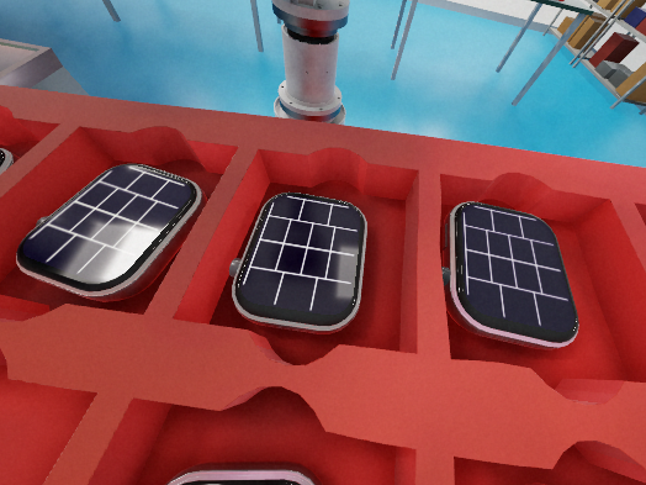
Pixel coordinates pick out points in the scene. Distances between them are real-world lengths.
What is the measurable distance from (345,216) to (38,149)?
11.9cm

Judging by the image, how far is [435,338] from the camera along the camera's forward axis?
2.25 inches

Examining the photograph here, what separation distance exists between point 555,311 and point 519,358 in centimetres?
1.9

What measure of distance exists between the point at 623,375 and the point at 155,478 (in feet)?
0.452

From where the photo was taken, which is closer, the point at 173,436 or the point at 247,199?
the point at 173,436

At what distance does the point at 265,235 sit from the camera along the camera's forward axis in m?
0.083

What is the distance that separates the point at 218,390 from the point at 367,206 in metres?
0.081

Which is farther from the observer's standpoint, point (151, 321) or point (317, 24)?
point (317, 24)

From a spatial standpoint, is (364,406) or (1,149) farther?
(1,149)

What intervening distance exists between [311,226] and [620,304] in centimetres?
11.0

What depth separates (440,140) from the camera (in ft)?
0.304

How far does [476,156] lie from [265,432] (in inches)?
4.75

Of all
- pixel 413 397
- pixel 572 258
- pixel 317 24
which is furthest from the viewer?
pixel 317 24

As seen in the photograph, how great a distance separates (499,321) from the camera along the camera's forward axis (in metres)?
0.063

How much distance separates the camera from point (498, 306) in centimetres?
6.5

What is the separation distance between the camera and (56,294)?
0.090 metres

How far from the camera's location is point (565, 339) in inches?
2.36

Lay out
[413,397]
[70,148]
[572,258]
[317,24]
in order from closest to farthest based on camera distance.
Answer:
[413,397] < [572,258] < [70,148] < [317,24]

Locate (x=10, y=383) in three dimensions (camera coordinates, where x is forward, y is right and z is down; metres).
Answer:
(0.079, -0.088, 0.040)

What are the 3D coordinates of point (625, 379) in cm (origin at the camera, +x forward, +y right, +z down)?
(6.2, 9.7, 4.3)

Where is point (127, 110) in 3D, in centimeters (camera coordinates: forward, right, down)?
(11.0, -8.3, -5.8)

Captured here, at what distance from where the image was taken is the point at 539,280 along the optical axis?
68 millimetres

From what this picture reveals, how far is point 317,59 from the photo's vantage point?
0.393 metres
